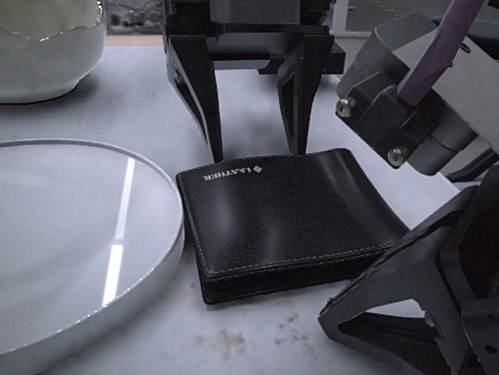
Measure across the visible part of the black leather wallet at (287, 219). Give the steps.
Actual span ≈ 10.7 cm
Opposite edges: (190, 238), (385, 202)
Span in pixels = sqrt((385 - 190)^2 + (238 - 202)^2) = 198 px
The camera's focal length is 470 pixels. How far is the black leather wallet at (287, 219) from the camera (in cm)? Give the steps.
Distance from the camera = focal length * actual span / span in pixels = 470 * 10.7 / 198 = 25.4 cm
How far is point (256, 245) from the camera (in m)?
0.22
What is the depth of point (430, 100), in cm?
12.8
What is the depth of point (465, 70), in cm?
13.5
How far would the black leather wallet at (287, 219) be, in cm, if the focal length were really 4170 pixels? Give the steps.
Distance from the camera = focal length * actual span / span in pixels = 4170 * 10.7 / 198 = 225.3 cm
